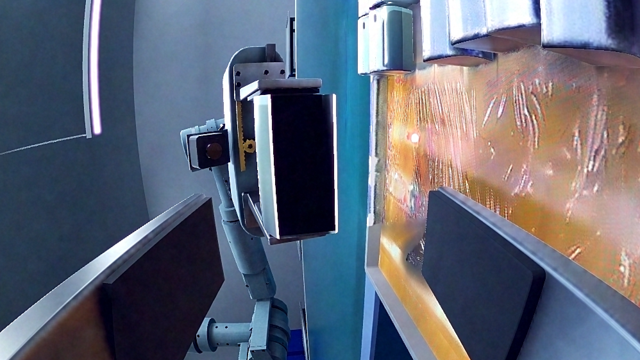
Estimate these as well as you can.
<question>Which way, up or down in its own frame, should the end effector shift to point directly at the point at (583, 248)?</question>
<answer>Down.</answer>
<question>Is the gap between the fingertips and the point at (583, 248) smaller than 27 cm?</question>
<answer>Yes.</answer>
